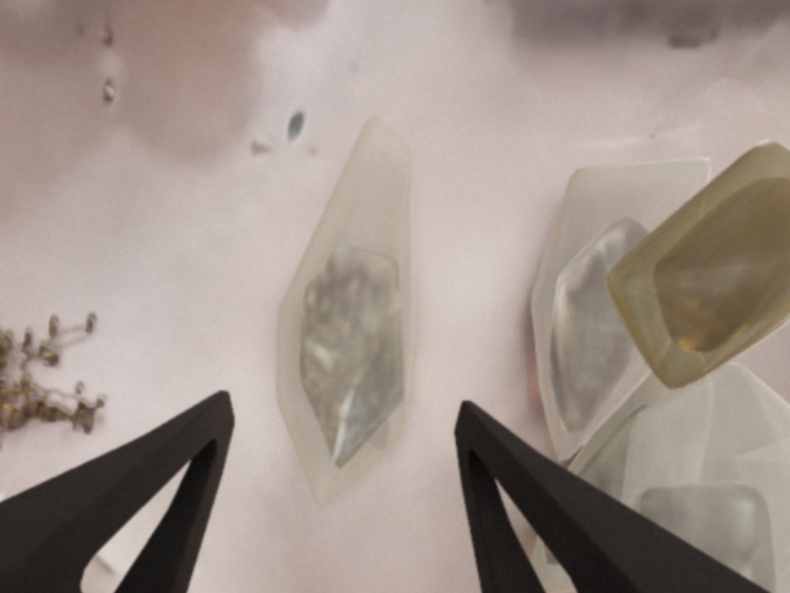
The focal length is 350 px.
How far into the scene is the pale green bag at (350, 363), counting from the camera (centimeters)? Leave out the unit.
14.7
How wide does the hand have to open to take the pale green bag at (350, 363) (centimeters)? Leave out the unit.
6.1
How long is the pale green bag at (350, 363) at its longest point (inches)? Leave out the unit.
5.7
